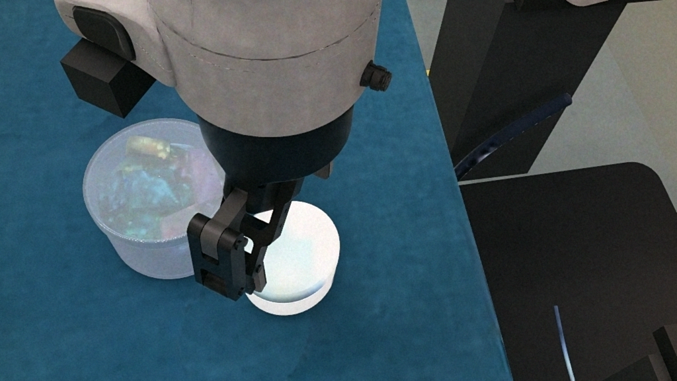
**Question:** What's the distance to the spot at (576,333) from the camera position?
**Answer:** 107.6 centimetres

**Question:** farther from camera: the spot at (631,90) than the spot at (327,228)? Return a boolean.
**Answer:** true

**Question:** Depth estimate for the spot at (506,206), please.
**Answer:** 119.2 centimetres

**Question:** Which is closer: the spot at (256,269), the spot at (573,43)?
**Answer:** the spot at (256,269)

